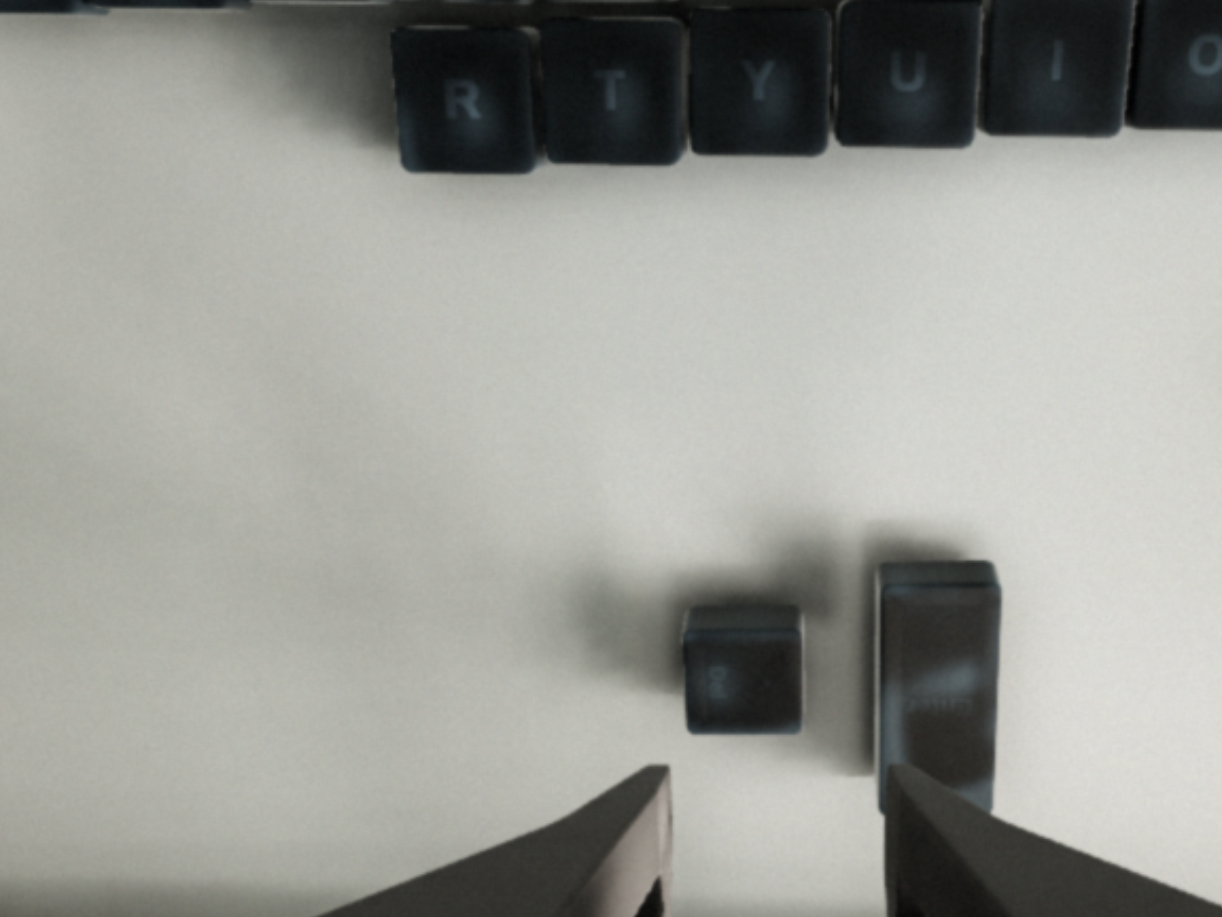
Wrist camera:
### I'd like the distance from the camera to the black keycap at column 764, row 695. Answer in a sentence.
The black keycap at column 764, row 695 has a depth from the camera of 176 mm.

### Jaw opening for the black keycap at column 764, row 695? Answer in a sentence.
The black keycap at column 764, row 695 is roughly 16 mm across.

